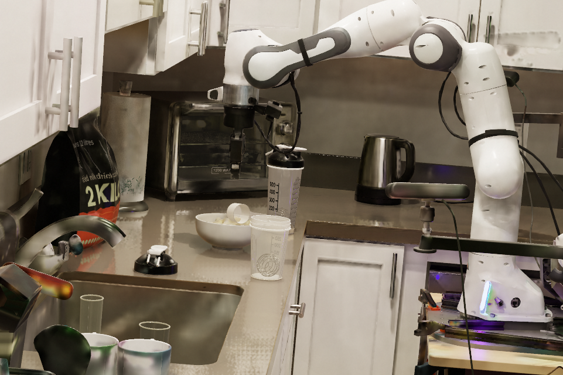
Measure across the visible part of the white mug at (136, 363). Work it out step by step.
Actual span: about 8.6 cm
Opposite edges: (117, 363), (169, 365)
Span in the image = sqrt((169 - 117)^2 + (365 - 363)^2) = 52 px
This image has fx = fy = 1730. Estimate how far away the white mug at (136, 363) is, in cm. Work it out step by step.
Depth = focal length * actual span / span in the image = 1730 * 8.6 / 52 = 286.1 cm
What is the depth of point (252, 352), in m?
3.159
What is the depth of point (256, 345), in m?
3.216
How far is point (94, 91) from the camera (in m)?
2.816
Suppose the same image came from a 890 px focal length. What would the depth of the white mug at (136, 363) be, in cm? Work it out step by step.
Depth = focal length * actual span / span in the image = 890 * 8.6 / 52 = 147.2 cm
